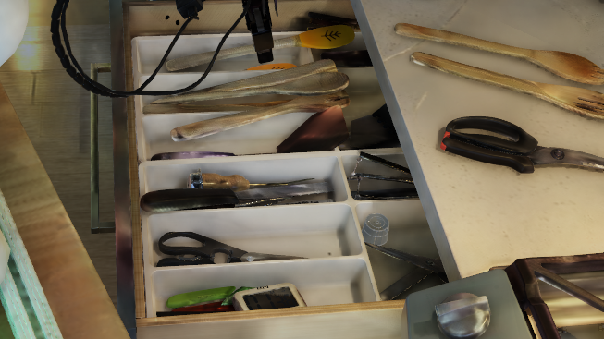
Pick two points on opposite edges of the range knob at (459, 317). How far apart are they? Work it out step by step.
Actual span ≈ 5.5 cm
Edges: (436, 321), (491, 312)
Apparent span = √((491 - 436)² + (321 - 312)²) = 56 px
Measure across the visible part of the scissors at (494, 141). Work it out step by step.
Actual span ≈ 16.9 cm
Edges: (445, 127), (580, 166)
Apparent span = √((580 - 445)² + (166 - 127)²) = 141 px
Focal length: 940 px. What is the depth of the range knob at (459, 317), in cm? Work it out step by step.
Depth = focal length · actual span / apparent span = 940 · 5.5 / 56 = 92.3 cm
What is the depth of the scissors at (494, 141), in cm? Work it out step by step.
Depth = focal length · actual span / apparent span = 940 · 16.9 / 141 = 112.7 cm
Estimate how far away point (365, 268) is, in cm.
117.2
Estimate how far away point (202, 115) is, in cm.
135.9
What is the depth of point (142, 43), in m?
1.49
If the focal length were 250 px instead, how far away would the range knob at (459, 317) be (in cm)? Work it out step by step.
Depth = focal length · actual span / apparent span = 250 · 5.5 / 56 = 24.6 cm
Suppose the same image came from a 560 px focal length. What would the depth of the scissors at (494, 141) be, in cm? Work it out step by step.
Depth = focal length · actual span / apparent span = 560 · 16.9 / 141 = 67.1 cm
